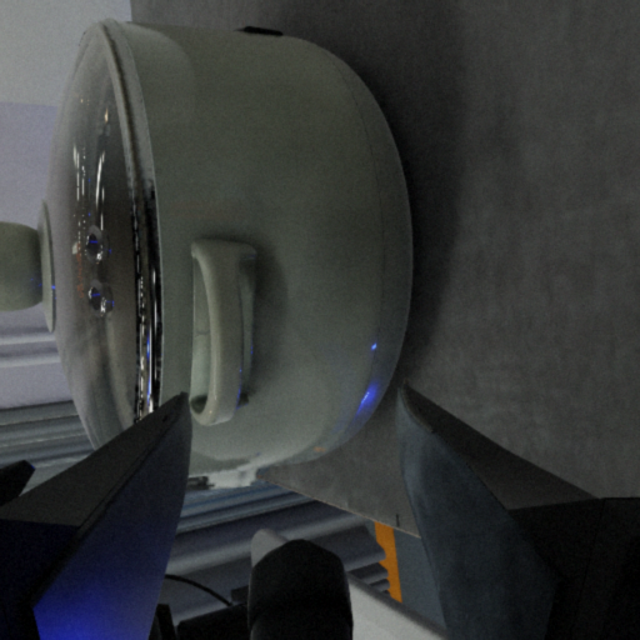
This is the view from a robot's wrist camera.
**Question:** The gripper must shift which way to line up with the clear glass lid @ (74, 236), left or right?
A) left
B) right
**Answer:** A

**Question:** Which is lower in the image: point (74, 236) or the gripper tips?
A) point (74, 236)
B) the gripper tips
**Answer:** B

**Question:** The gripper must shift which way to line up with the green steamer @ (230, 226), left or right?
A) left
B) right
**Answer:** A

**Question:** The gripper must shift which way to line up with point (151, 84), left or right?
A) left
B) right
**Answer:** A

